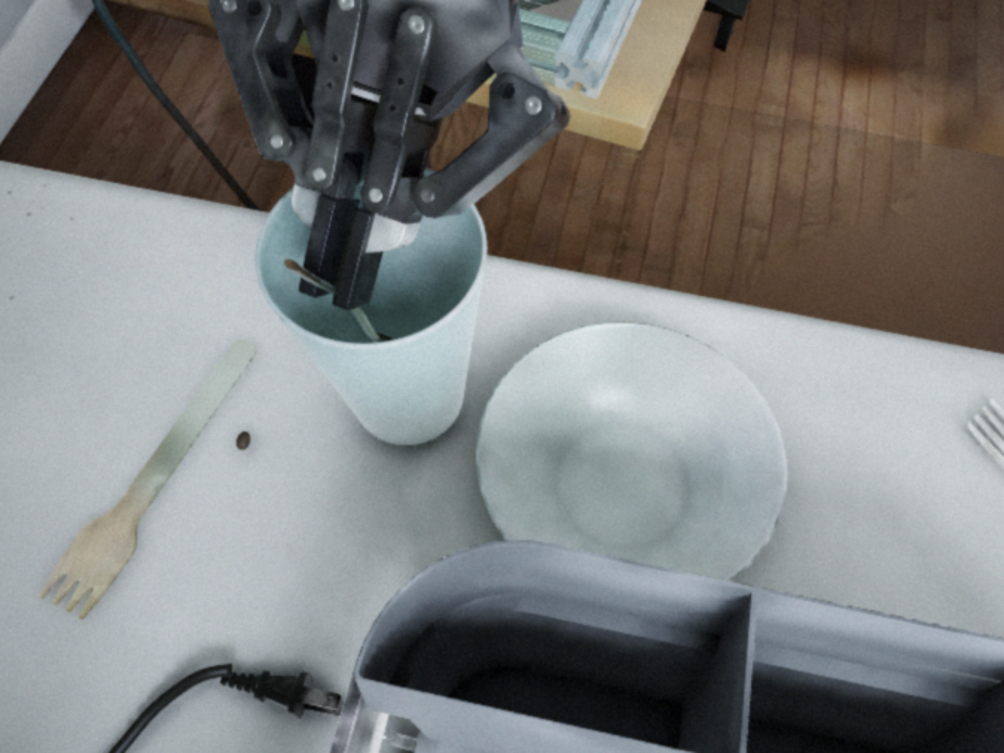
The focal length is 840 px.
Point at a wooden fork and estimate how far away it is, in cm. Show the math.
Pixel: (88, 558)
Edges: (77, 583), (252, 343)
Apparent size = √((252 − 77)² + (583 − 343)²) = 297 px
Actual size ≈ 14.4 cm
Distance = focal length × actual size ÷ apparent size = 840 × 14.4 ÷ 297 = 40.7 cm
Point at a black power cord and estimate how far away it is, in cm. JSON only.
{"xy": [286, 695], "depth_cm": 36.4}
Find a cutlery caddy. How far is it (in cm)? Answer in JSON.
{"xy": [795, 715], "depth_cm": 30.9}
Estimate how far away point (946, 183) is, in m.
1.702
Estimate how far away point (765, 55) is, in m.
1.853
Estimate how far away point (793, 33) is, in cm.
188.6
